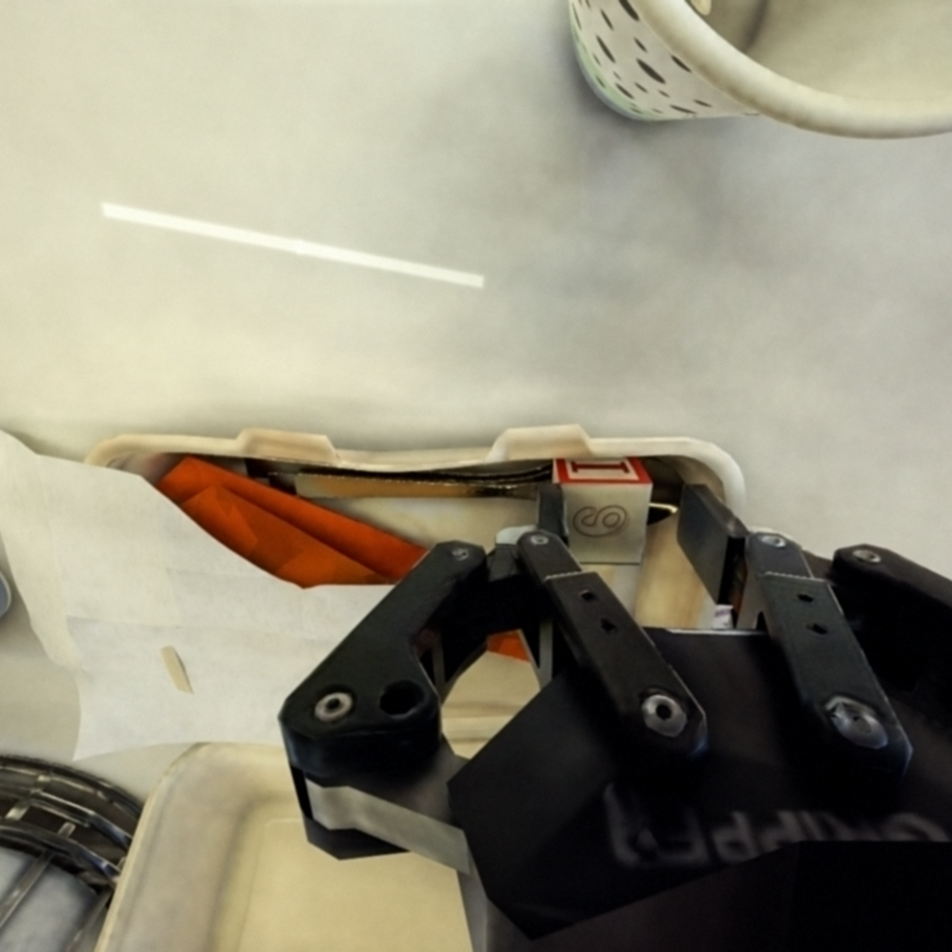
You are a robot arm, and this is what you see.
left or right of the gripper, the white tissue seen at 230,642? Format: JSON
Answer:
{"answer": "left"}
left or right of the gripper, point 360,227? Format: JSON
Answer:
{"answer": "left"}
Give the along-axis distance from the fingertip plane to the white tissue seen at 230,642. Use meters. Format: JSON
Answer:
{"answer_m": 0.011}
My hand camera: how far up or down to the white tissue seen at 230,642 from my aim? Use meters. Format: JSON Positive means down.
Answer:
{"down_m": 0.068}
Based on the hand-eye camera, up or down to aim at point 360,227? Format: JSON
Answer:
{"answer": "up"}
